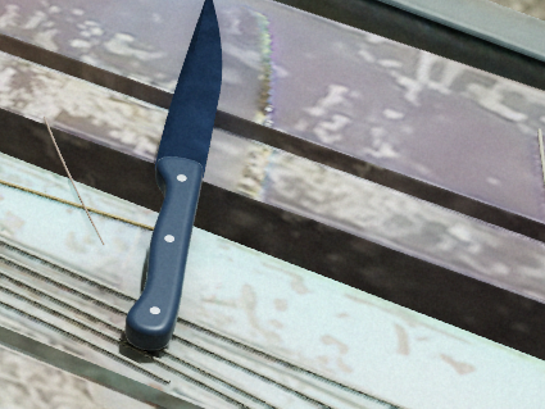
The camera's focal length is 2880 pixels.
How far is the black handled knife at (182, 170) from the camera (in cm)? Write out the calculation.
Real size: about 2.2 cm
Endpoints: (155, 165), (203, 175)
Size in pixels = sqrt((203 - 155)^2 + (175 - 165)^2) = 49 px
Depth = focal length * real size / size in pixels = 2880 * 2.2 / 49 = 129.3 cm
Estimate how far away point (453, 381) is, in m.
1.188
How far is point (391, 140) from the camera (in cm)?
130.0
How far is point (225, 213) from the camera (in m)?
1.289
